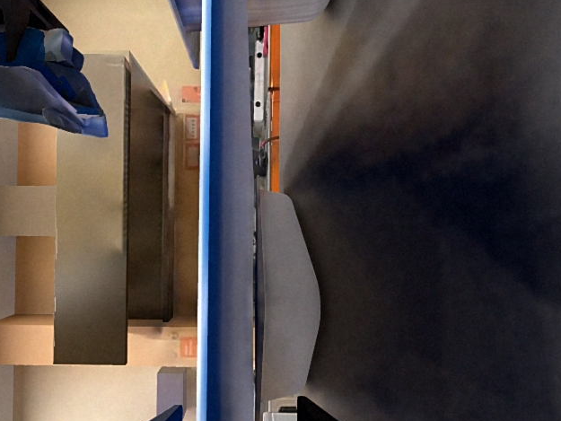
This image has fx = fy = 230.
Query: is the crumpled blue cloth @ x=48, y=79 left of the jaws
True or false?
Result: True
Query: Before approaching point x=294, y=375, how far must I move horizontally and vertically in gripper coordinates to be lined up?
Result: 55 mm to the right, then 112 mm down
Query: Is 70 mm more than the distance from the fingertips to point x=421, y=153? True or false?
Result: False
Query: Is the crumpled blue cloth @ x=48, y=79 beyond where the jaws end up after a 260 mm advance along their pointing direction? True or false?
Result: False
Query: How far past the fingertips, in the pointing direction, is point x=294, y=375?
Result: Approximately 217 mm
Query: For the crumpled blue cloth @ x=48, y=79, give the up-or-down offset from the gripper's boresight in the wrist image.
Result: 230 mm up
